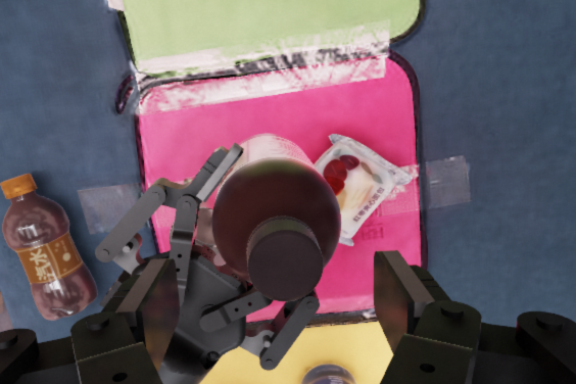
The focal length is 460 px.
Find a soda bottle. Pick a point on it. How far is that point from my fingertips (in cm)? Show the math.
Where the fingertips would meet: pixel (275, 283), depth ≈ 15.0 cm
Soda bottle: pixel (44, 247), depth ≈ 47.4 cm
Forward = object depth − fingertip depth = 47.4 − 15.0 = 32.4 cm
Right of the fingertips ≈ -22.9 cm
Down from the fingertips ≈ 2.7 cm
Total distance = √(forward² + right² + down²) = √(32.4² + (-22.9)² + 2.7²) = 39.8 cm
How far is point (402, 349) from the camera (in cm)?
8.3
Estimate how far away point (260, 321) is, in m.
0.55
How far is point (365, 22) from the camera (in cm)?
46.1
